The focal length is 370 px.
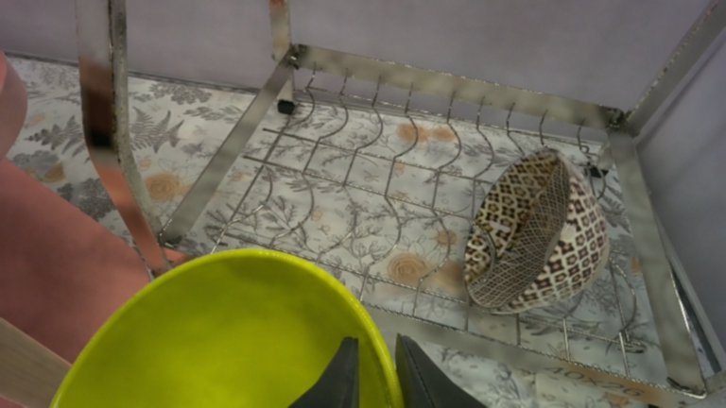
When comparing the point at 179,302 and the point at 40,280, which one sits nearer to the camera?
the point at 179,302

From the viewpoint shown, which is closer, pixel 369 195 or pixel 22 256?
pixel 22 256

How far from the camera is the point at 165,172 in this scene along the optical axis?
1.279 ft

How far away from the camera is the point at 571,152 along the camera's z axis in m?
0.468

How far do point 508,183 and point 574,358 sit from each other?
0.483ft

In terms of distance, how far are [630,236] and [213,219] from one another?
1.374 feet

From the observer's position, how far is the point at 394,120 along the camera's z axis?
482 mm

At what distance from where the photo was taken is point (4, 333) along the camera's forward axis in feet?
0.522

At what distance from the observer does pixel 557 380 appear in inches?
11.10

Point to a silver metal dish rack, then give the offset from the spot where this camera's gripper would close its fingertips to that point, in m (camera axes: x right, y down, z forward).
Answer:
[91, 15], offset (-0.132, -0.129, 0.058)

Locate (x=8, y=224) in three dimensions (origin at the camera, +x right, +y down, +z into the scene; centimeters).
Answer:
(-28.3, 1.6, 29.8)

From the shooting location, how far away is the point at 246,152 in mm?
420

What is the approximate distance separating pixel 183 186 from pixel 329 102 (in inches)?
9.19

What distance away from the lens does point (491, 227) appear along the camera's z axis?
12.79 inches

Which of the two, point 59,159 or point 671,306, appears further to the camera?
point 59,159

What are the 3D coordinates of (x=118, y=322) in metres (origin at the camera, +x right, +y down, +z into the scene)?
(-0.084, 0.041, 0.128)

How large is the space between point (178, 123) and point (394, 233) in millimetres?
292

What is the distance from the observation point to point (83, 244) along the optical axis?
0.292m
